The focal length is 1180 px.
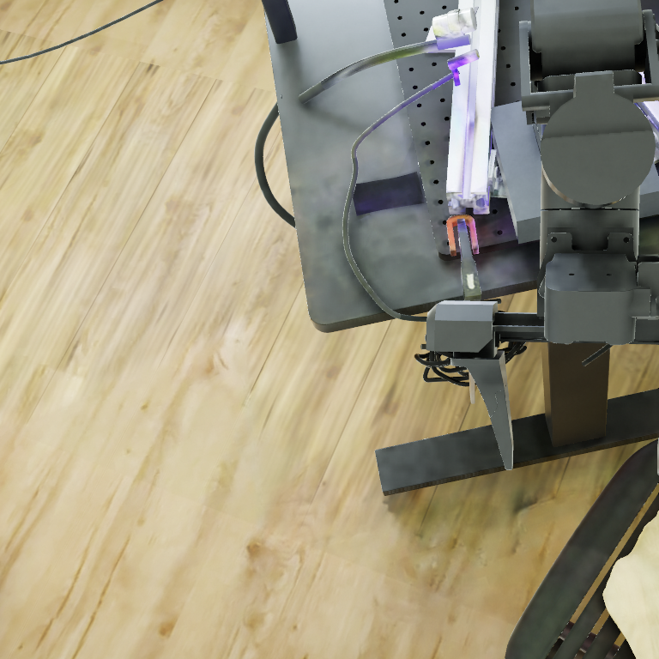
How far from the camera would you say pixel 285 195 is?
2190 mm

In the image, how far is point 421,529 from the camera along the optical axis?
1846 mm

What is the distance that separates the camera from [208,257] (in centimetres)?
215.9

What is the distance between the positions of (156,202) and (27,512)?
629 mm

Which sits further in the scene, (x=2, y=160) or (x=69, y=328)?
(x=2, y=160)

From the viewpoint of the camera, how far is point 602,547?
129.6 cm

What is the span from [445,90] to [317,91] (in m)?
0.139

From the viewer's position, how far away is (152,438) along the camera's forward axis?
2.011 m

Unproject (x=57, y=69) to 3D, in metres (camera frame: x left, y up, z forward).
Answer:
(0.561, 0.536, 2.449)

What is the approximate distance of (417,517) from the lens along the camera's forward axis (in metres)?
1.856

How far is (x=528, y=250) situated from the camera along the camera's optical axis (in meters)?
1.180

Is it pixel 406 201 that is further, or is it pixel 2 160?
pixel 2 160

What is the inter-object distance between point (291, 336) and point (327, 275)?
84.5 cm

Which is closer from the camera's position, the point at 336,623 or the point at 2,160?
the point at 336,623

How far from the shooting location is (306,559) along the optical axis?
185.9cm

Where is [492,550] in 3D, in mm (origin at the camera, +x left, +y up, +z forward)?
(-250, -337, 1809)

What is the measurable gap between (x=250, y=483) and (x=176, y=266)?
1.499 ft

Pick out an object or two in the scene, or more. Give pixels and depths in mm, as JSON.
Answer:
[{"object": "loose cord", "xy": [378, 121], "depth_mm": 1193}]
